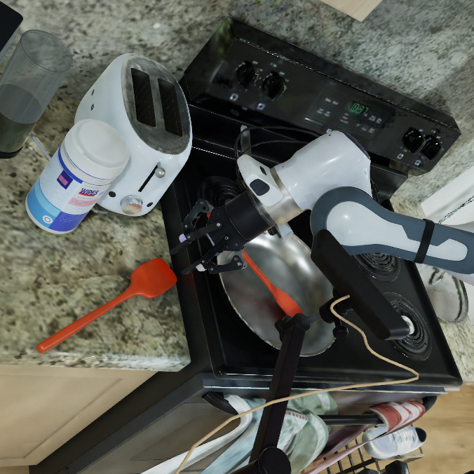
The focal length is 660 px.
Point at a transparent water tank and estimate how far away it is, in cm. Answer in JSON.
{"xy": [23, 98], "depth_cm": 109.4}
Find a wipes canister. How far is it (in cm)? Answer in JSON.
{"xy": [61, 193], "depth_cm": 110.4}
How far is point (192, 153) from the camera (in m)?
1.46
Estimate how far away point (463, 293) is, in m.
1.96
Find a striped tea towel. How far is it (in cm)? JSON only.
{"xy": [402, 417], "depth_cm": 148.7}
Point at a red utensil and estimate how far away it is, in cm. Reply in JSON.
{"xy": [158, 280], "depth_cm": 126.4}
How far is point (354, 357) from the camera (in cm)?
142.0
